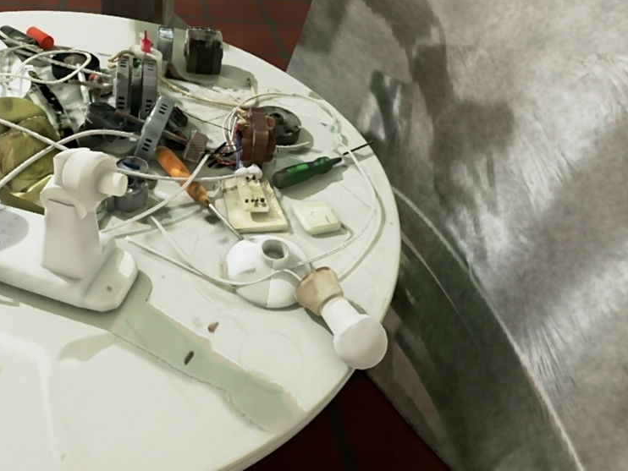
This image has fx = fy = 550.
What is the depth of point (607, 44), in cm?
78.9
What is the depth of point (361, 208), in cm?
83.6
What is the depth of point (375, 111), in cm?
114.5
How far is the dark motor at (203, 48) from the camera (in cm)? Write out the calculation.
Real size: about 8.4 cm
Edge pixels: (203, 27), (203, 75)
Size in the image = 75 - 27 = 48 px
Depth = focal length * real size / size in the image = 550 * 8.4 / 48 = 96.2 cm
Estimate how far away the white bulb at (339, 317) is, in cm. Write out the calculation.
Real size: about 12.8 cm
Edge pixels: (304, 277), (378, 362)
Size in the image = sqrt((378 - 304)^2 + (362 - 277)^2) = 113 px
Depth = focal length * real size / size in the image = 550 * 12.8 / 113 = 62.3 cm
